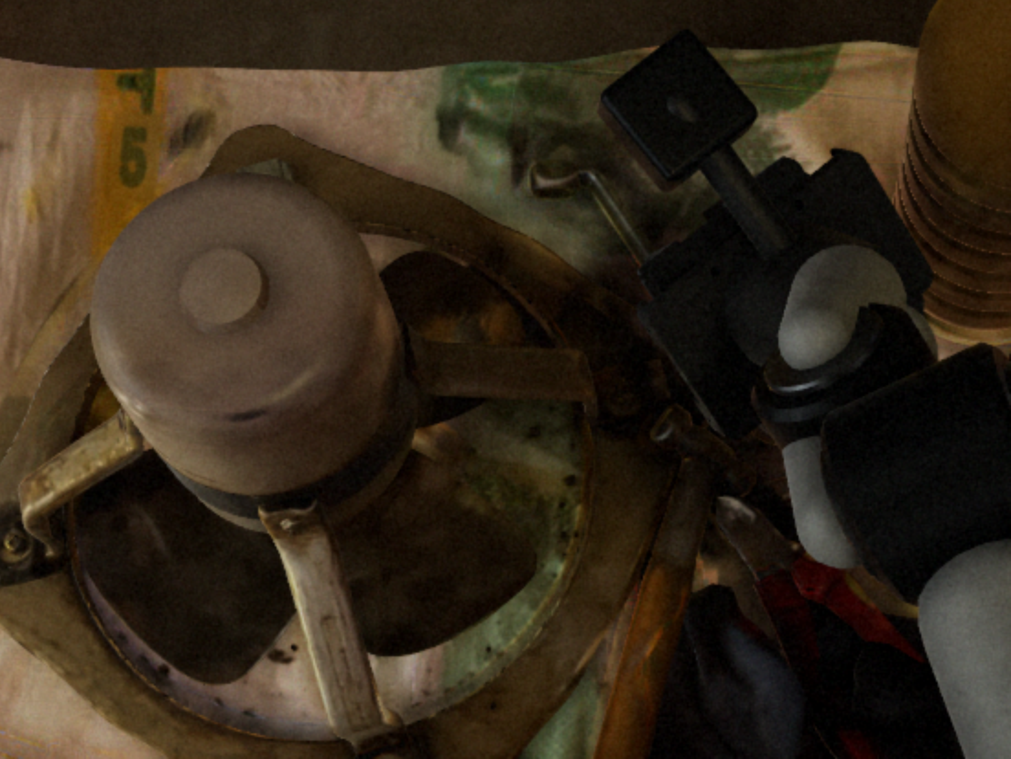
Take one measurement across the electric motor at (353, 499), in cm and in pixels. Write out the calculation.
Real size ≈ 28.4 cm
Edges: (64, 344), (604, 634)
Size in the image = √((604 - 64)² + (634 - 344)²) = 613 px
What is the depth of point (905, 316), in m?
0.644
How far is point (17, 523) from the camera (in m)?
0.904
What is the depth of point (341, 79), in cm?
97.8
